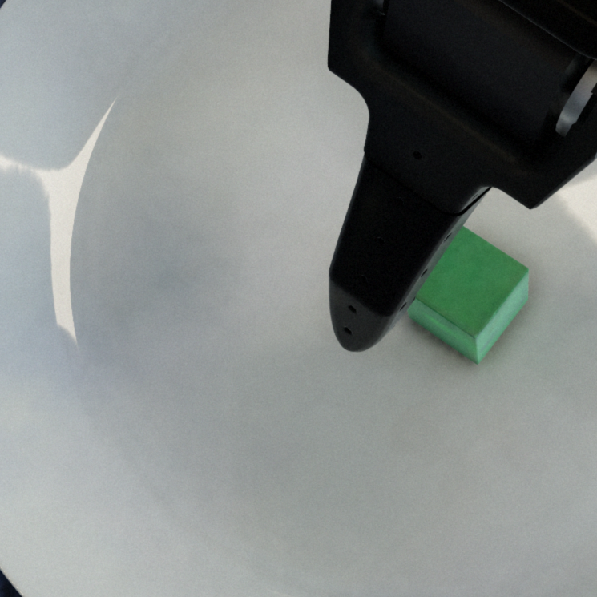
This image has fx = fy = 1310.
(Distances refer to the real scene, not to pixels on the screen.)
The distance from the spot at (117, 538) to the spot at (365, 536) is 5.6 centimeters.
The range from the camera to the spot at (365, 536) is 29.5 centimeters.
The range from the camera to the spot at (383, 202) is 21.5 centimeters.
The spot at (326, 506) has a depth from the camera of 29.9 centimeters.
Depth comparison of the spot at (117, 538) and the spot at (187, 87): the farther is the spot at (187, 87).
The spot at (336, 82) has a depth from the camera of 33.4 centimeters.
From the viewpoint of this photo, the spot at (488, 163) is 19.9 centimeters away.
